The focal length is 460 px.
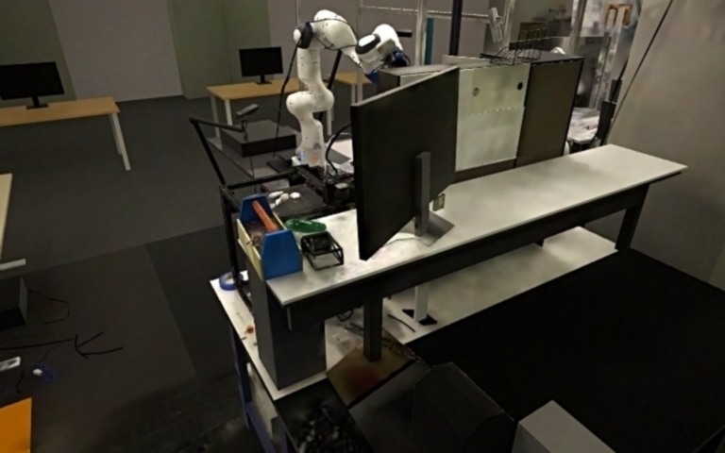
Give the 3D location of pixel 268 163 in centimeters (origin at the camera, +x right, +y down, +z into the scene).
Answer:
(-54.1, -36.1, 263.2)

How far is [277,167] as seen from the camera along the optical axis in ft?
8.454

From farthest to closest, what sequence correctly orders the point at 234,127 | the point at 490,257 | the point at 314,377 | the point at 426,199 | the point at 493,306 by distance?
1. the point at 234,127
2. the point at 493,306
3. the point at 490,257
4. the point at 314,377
5. the point at 426,199

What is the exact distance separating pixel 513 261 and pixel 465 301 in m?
0.414

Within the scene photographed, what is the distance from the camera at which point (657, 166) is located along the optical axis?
1916 millimetres

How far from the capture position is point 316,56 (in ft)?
7.194

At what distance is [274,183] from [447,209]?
1.153 meters

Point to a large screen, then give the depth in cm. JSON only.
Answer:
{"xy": [403, 145], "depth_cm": 118.3}

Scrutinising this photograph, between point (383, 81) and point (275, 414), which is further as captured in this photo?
point (275, 414)

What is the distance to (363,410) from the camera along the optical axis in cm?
139.4

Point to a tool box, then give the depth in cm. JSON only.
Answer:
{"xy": [271, 251], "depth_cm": 114.2}

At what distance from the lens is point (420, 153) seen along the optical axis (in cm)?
128.7

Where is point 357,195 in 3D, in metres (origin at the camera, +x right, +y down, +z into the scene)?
(-0.012, -0.071, 1.056)

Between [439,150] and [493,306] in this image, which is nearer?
[439,150]

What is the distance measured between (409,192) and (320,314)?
1.450 ft

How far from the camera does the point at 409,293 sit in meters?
1.919

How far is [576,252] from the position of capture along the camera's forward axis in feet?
7.282

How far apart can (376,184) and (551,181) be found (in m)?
0.974

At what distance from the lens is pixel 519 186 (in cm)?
172.5
